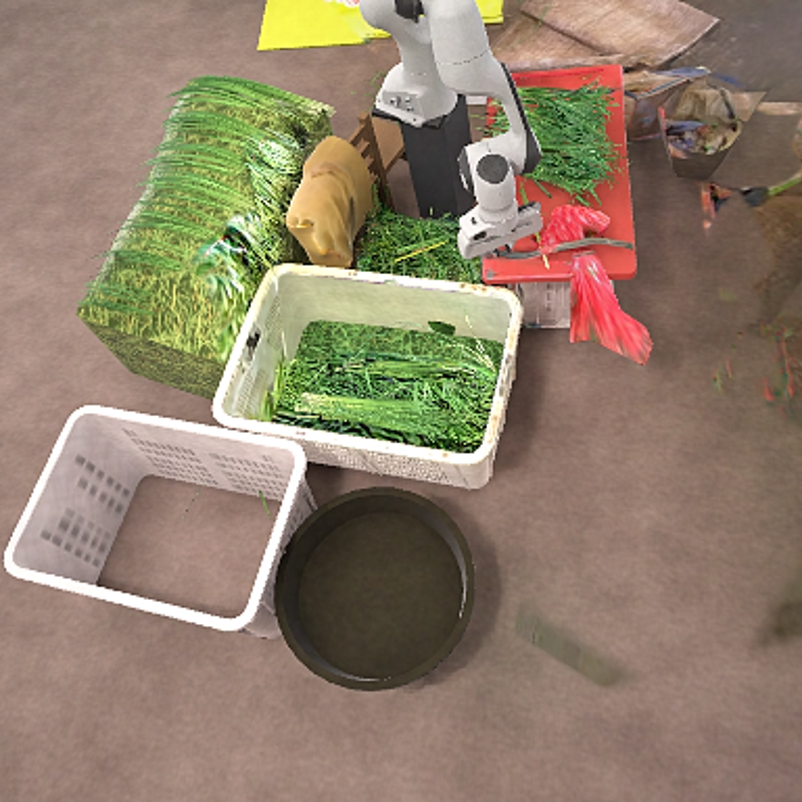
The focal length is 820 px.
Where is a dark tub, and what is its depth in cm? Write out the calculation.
Pixel: (351, 585)
Edge pixels: (374, 487), (374, 691)
Apparent size = 691 − 487 = 204 px
Real size ≈ 45.7 cm
Distance = focal length × real size / apparent size = 820 × 45.7 / 204 = 183.7 cm
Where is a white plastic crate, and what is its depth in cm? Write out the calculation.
Pixel: (260, 345)
Edge pixels: (232, 350), (509, 391)
Apparent size = √((509 − 232)² + (391 − 350)²) = 280 px
Real size ≈ 69.5 cm
Distance = focal length × real size / apparent size = 820 × 69.5 / 280 = 203.5 cm
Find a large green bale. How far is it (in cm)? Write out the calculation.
Pixel: (228, 151)
Edge pixels: (152, 379), (280, 90)
Apparent size = √((280 − 152)² + (379 − 90)²) = 316 px
Real size ≈ 93.0 cm
Distance = focal length × real size / apparent size = 820 × 93.0 / 316 = 241.3 cm
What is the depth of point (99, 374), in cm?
253.0
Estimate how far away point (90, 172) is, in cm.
296.5
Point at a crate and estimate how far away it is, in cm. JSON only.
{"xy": [84, 521], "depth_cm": 213.4}
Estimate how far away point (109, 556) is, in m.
2.235
